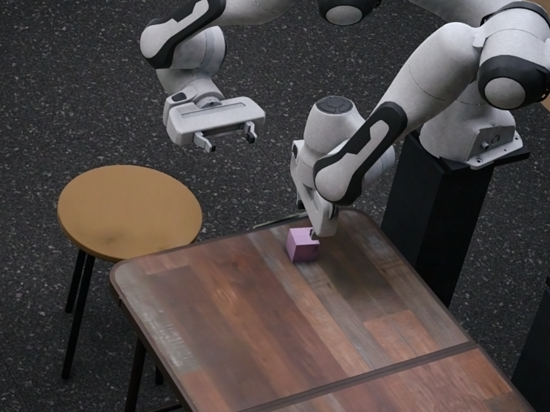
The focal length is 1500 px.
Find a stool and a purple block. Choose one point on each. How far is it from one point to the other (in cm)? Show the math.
Stool: pixel (149, 220), depth ~ 340.7 cm
Purple block: pixel (301, 247), depth ~ 298.7 cm
Gap across the image ~ 34.1 cm
Depth gap = 340.7 - 298.7 = 42.0 cm
Straight-line distance = sqrt(gap across the image**2 + depth gap**2) = sqrt(34.1**2 + 42.0**2) = 54.1 cm
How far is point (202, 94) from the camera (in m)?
3.01
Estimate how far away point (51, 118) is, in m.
4.36
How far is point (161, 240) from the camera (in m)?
3.36
